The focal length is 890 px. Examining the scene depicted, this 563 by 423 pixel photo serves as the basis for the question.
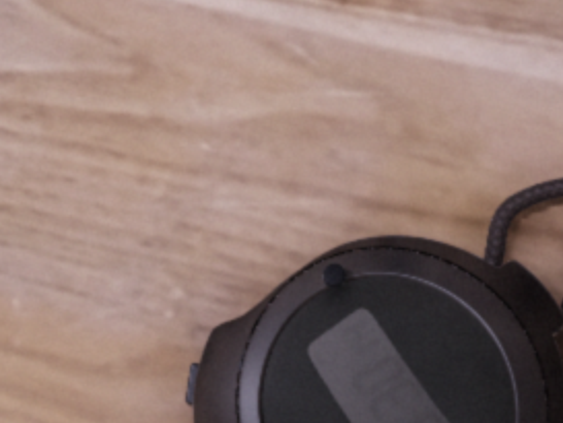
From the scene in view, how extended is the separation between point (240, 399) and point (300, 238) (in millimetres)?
43

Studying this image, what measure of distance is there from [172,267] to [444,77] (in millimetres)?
76

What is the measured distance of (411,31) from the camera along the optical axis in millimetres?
211

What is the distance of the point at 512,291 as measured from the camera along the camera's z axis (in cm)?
16.9

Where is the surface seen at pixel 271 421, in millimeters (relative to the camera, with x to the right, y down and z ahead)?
(-2, 37, 162)

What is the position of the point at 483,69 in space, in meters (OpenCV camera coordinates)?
(0.047, -0.033, 0.206)

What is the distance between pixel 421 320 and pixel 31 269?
8.7 centimetres

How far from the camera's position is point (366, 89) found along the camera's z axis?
0.207 metres

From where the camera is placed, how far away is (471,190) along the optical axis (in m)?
0.195

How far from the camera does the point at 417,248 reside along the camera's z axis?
6.78 inches

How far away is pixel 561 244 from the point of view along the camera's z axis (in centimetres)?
18.9

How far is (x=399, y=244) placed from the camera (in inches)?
6.80

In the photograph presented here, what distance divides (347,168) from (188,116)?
39mm

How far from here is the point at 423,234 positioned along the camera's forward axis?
193 mm

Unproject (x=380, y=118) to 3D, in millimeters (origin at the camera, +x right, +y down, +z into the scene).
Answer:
(23, -21, 204)

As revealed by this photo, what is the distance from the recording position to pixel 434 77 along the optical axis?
20.6 cm

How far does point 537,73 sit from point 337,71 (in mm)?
46

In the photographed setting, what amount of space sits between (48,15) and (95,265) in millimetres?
68
